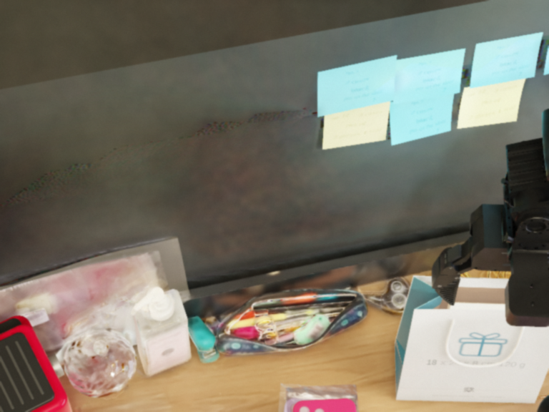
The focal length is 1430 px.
- Can you measure the pump bottle seen at <159, 344> to the surface at <480, 232>?
- 0.47 m
- In the actual world, the teal stapler seen at <196, 332> is how far from the navy pencil case seen at <359, 305>?
- 0.22 m
- Please report the distance between the lens and the pump bottle seen at <159, 344>.
- 1.80 m
- Check whether the distance from the camera to the cut glass jar seen at <111, 370> exceeds 1 m.
- yes
- what depth is the teal stapler seen at <196, 332> at
- 1.89 m
- farther from camera: the surface at <6, 7> than the surface at <212, 300>?
- no
- Less than 2.8 m from the camera: is that where the surface at <480, 232> is?
- yes
